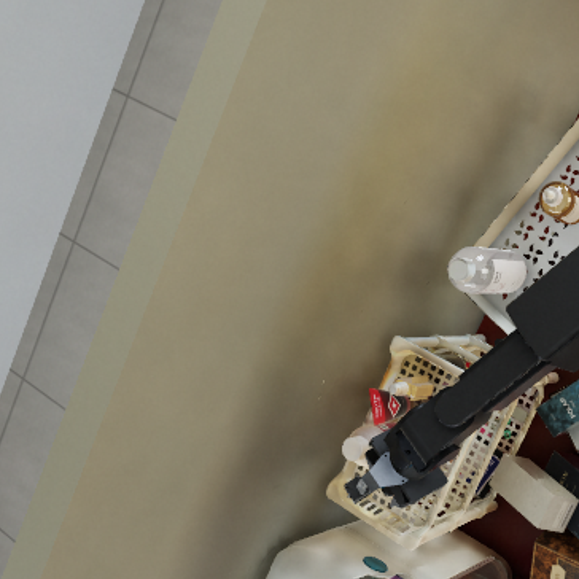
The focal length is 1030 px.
Checking: how far is the point at (287,124) from my camera right now, in feet?
Answer: 3.6 ft.
Checking: how far is the point at (271,287) from my camera right now, in feet?
Answer: 4.0 ft.
Checking: how far is the clear bottle at (498,271) from my camera right now, in feet?
Answer: 4.6 ft.
Checking: how far is the point at (180,427) from my camera right now, in feet?
Answer: 4.0 ft.
Checking: how far is the point at (501,183) from my camera right now, in feet?
Answer: 5.4 ft.
Checking: how far is the point at (213,377) from my camera right now, in feet?
Answer: 4.0 ft.
